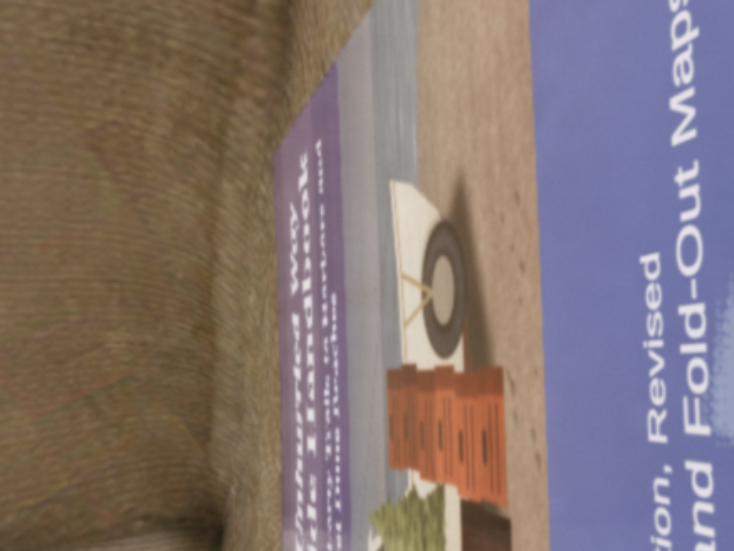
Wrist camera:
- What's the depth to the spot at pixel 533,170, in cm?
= 10.4
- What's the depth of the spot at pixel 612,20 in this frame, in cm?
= 8.8
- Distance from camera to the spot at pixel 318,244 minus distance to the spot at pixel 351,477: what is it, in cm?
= 3.0
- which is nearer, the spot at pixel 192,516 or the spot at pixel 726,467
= spot at pixel 726,467
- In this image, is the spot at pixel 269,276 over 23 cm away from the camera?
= Yes.
